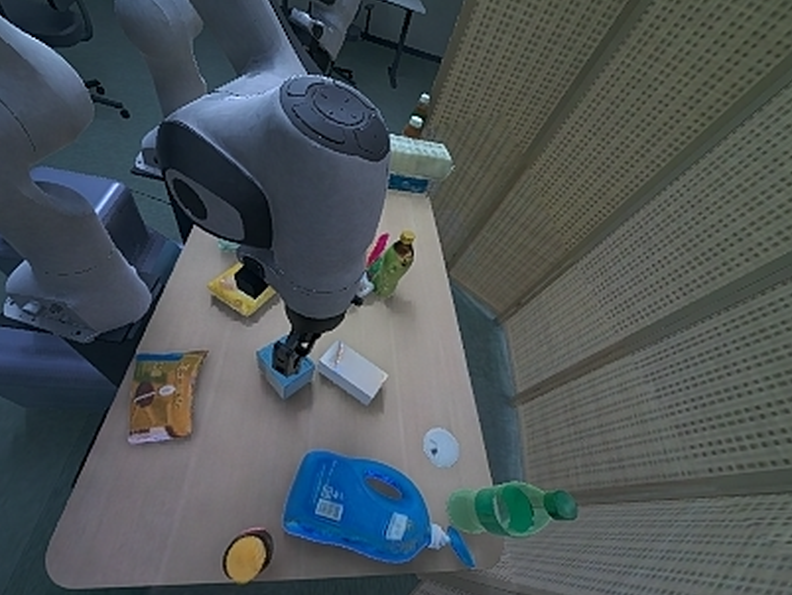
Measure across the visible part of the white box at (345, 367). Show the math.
Actual size ≈ 12.5 cm
Opposite edges: (325, 353), (377, 390)
Size in pixels = √((377 − 325)² + (390 − 353)²) = 64 px
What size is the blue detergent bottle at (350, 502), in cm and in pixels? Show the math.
Actual size ≈ 21.3 cm
Opposite edges: (291, 485), (431, 526)
Size in pixels = √((431 − 291)² + (526 − 485)²) = 146 px
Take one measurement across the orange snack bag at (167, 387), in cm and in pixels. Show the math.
Actual size ≈ 15.0 cm
Opposite edges: (165, 439), (170, 352)
Size in pixels = √((170 − 165)² + (439 − 352)²) = 87 px
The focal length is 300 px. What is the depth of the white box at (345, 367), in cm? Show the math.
Depth = focal length × actual size ÷ size in pixels = 300 × 12.5 ÷ 64 = 58.6 cm
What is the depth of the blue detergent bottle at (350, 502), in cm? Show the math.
Depth = focal length × actual size ÷ size in pixels = 300 × 21.3 ÷ 146 = 43.8 cm
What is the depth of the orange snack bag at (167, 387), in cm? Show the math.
Depth = focal length × actual size ÷ size in pixels = 300 × 15.0 ÷ 87 = 51.7 cm
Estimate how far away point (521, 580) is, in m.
0.727
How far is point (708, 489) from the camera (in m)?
0.719
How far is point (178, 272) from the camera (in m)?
0.667
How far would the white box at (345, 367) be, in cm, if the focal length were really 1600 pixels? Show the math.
Depth = focal length × actual size ÷ size in pixels = 1600 × 12.5 ÷ 64 = 312.5 cm
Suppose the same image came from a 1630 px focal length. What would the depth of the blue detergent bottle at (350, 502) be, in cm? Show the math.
Depth = focal length × actual size ÷ size in pixels = 1630 × 21.3 ÷ 146 = 237.8 cm
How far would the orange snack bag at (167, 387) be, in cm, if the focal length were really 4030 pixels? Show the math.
Depth = focal length × actual size ÷ size in pixels = 4030 × 15.0 ÷ 87 = 694.8 cm
